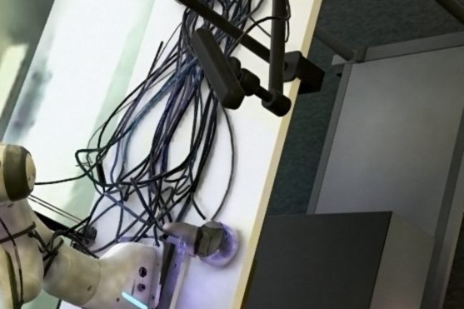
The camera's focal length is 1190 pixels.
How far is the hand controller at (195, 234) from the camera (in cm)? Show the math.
Physical size ~ 15.3 cm
Endpoints: (169, 222), (235, 252)
Size in pixels = sqrt((235 - 169)**2 + (252 - 222)**2) = 72 px
Depth = focal length * physical size / size in pixels = 1190 * 15.3 / 72 = 252.9 cm
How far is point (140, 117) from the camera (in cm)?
294.3
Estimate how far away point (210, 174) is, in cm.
266.8
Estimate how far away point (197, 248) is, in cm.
253.3
